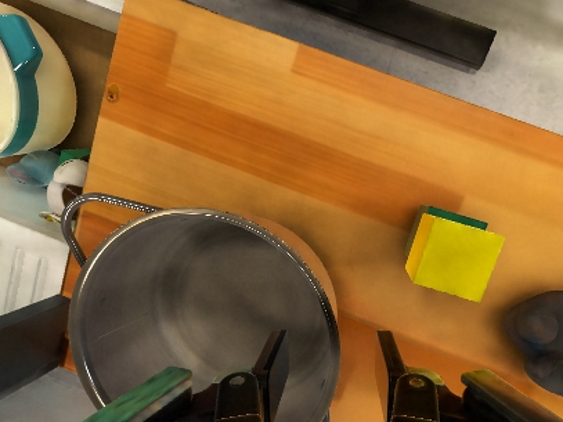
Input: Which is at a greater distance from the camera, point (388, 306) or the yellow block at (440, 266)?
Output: Point (388, 306)
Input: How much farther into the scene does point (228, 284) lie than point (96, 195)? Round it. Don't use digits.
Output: Five centimetres
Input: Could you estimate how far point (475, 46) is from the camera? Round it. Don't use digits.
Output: Sixty-four centimetres
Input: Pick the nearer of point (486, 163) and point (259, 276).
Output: Point (486, 163)
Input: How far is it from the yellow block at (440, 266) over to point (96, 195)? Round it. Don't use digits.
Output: Fifteen centimetres
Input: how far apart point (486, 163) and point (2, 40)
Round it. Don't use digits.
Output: Thirty-three centimetres
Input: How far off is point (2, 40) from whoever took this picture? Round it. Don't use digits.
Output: Twenty-eight centimetres
